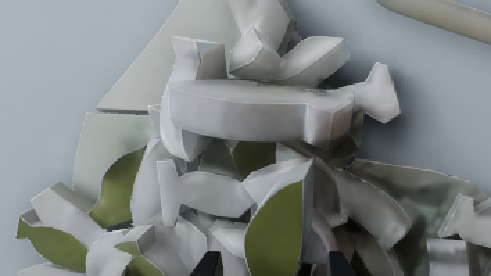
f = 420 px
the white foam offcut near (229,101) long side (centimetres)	5.9
